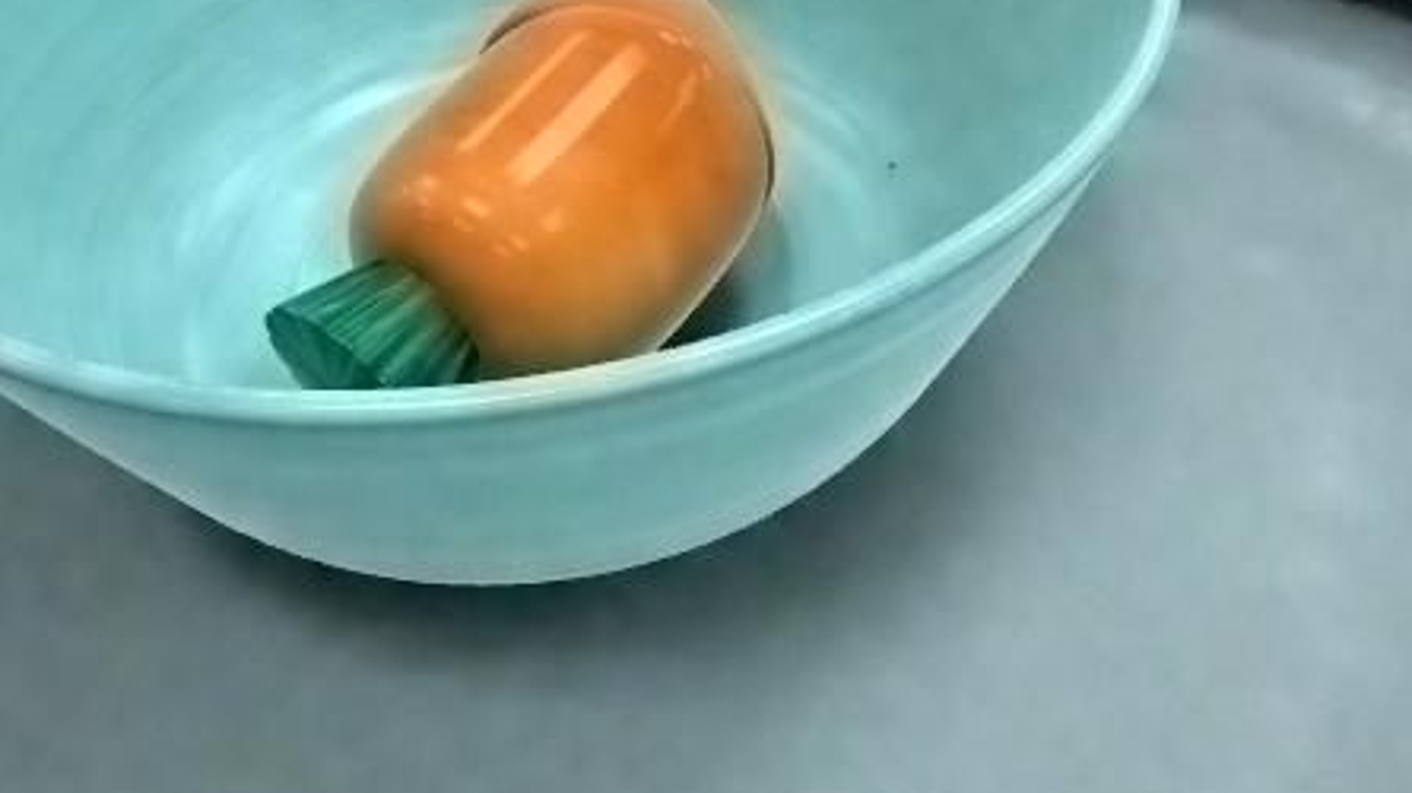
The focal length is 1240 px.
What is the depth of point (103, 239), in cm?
14.3
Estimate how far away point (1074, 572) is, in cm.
12.3
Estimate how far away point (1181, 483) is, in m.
0.130
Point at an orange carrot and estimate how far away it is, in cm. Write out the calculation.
Location: (572, 252)
Endpoints: (419, 117), (666, 338)
Size in pixels = √((666 - 419)² + (338 - 117)²) = 331 px
True size ≈ 3.2 cm
Depth = focal length · true size / size in pixels = 1240 · 3.2 / 331 = 12.0 cm
